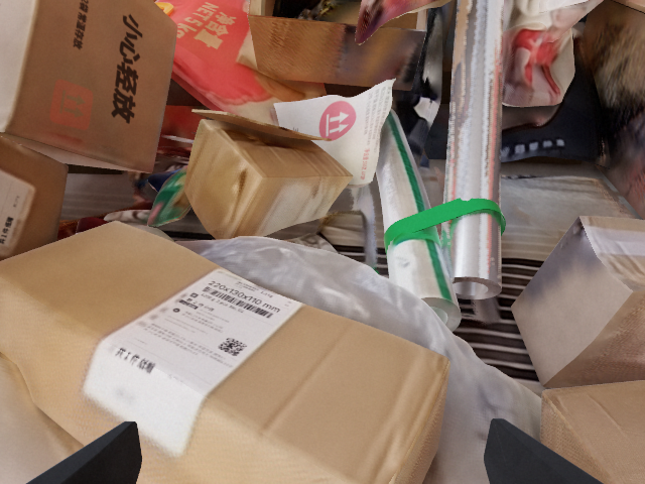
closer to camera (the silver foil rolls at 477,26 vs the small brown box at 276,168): small brown box
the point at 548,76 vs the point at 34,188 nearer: point at 34,188
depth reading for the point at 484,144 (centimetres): 46
